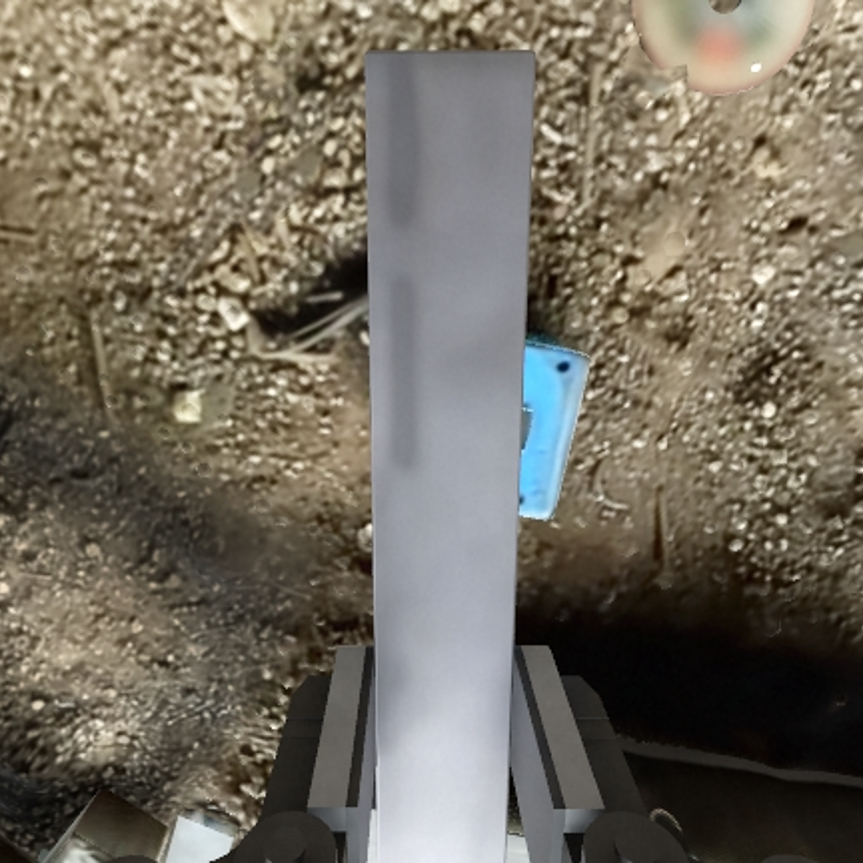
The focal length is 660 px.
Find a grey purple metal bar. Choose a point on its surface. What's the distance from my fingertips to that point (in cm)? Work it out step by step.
Where the fingertips would meet: at (443, 711), depth ≈ 11.7 cm
Grey purple metal bar: at (432, 730), depth ≈ 11.8 cm
Forward = object depth - fingertip depth = 11.8 - 11.7 = 0.1 cm
Right of the fingertips ≈ -0.2 cm
Down from the fingertips ≈ 0.4 cm
Straight-line distance = √(forward² + right² + down²) = √(0.1² + (-0.2)² + 0.4²) = 0.5 cm
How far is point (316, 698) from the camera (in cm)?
11.0
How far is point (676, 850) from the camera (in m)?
0.078
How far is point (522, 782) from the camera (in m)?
0.108
